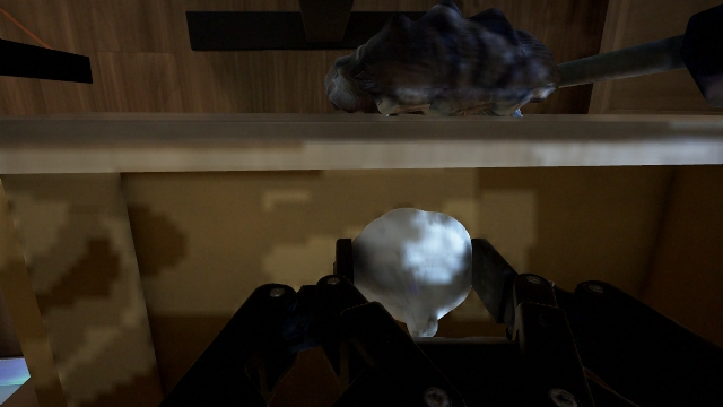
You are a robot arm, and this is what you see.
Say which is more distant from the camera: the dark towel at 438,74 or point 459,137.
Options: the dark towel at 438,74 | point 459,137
the dark towel at 438,74
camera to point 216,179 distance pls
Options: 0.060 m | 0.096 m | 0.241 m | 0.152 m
0.241 m
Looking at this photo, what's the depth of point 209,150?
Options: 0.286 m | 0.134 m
0.134 m
